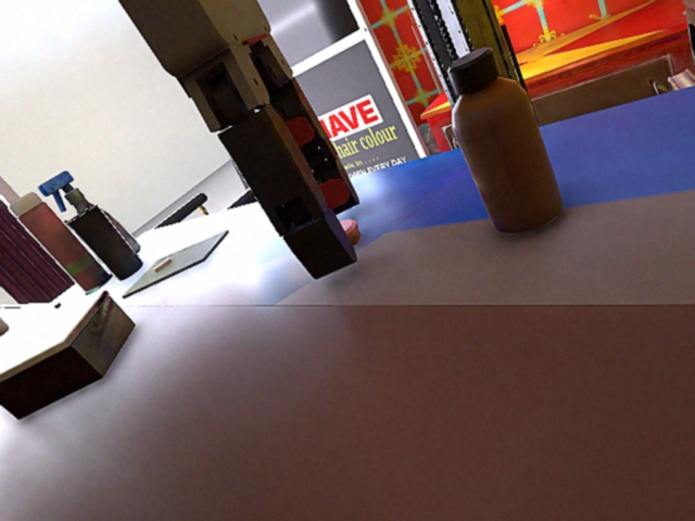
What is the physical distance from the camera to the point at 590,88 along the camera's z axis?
6.115ft

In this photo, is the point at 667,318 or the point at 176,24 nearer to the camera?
the point at 667,318

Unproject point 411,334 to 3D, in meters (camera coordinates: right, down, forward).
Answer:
(0.040, 0.047, 0.297)

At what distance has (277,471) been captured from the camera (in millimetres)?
257

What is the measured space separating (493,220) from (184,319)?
0.34 meters

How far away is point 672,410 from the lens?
0.18 metres

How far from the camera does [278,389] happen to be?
0.32 meters

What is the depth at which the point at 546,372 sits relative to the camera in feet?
0.73

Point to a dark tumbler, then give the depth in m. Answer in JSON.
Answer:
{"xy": [104, 231], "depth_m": 0.763}

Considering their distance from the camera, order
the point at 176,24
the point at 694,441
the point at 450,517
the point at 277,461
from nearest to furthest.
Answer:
the point at 694,441 < the point at 450,517 < the point at 277,461 < the point at 176,24

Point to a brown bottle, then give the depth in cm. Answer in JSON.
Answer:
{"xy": [487, 114], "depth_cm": 28.5}

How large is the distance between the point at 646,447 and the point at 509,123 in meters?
0.19

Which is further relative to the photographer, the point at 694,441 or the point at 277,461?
the point at 277,461

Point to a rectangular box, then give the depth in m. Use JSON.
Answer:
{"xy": [67, 338], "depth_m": 0.469}

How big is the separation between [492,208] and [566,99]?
74.89 inches

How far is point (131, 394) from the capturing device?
424 millimetres

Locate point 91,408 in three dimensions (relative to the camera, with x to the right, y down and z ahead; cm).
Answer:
(-23.9, 13.8, 44.1)

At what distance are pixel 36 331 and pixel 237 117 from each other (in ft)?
1.33

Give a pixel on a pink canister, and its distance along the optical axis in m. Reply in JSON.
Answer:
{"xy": [59, 234], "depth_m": 0.795}

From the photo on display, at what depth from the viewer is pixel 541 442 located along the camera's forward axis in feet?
0.64

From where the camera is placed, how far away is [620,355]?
21.1 cm
